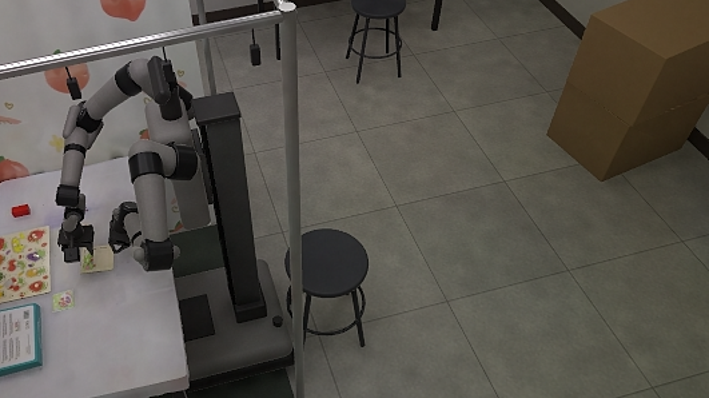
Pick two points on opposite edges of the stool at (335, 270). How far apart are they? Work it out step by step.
Physical size ≈ 41.9 cm
Opposite edges: (335, 230), (335, 335)
Size in the image = 335 − 230 = 105 px
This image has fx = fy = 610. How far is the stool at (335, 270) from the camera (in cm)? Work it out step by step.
Depth = focal length × physical size ÷ size in the image = 610 × 41.9 ÷ 105 = 243.4 cm
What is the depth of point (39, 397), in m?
1.714
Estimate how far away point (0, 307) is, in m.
1.917
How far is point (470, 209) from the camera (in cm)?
309.3
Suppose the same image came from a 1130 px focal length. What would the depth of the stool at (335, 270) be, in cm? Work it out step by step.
Depth = focal length × physical size ÷ size in the image = 1130 × 41.9 ÷ 105 = 450.9 cm
